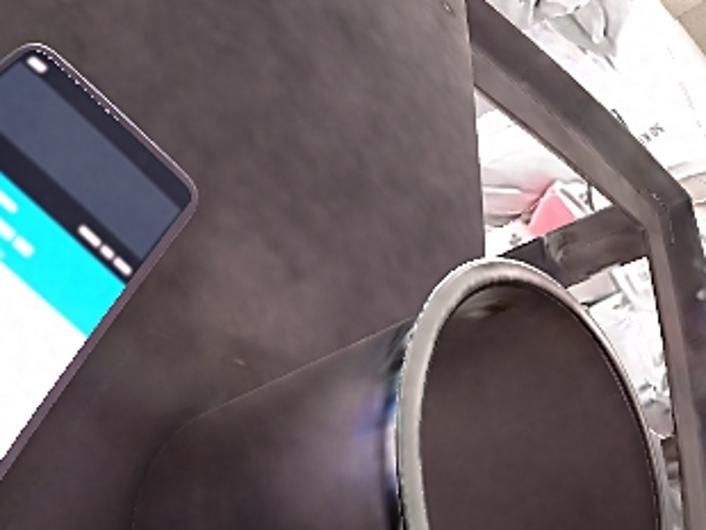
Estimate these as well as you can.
[request] Has point (568, 362) got more than 40 centimetres of space between it and the camera?
[reply] no
[request] How far away from the viewer does point (37, 201) sit? [cm] Just the number.
[reply] 20.2
[request] Determine whether the metal cylinder at (427, 462) is located at a distance greater than 40 centimetres from the camera.
[reply] no
[request] How far is point (290, 485) from where the picture was taken? [cm] Just the number.
[reply] 16.4
